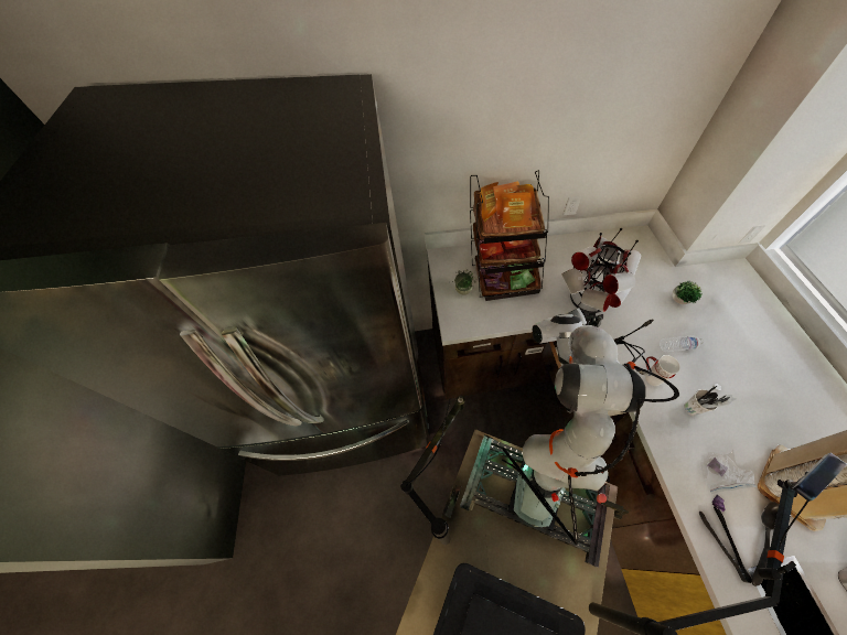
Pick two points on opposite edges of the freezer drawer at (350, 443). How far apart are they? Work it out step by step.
Real size ≈ 85.6 cm
Opposite edges: (251, 463), (426, 428)
Size in pixels = √((426 − 251)² + (463 − 428)²) = 178 px
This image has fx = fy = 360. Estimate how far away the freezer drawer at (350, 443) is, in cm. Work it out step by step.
Depth = focal length × real size ÷ size in pixels = 360 × 85.6 ÷ 178 = 173.1 cm
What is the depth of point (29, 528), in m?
0.984
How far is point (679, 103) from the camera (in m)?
1.568
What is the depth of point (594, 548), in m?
1.277
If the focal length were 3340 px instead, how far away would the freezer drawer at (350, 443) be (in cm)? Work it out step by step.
Depth = focal length × real size ÷ size in pixels = 3340 × 85.6 ÷ 178 = 1606.2 cm
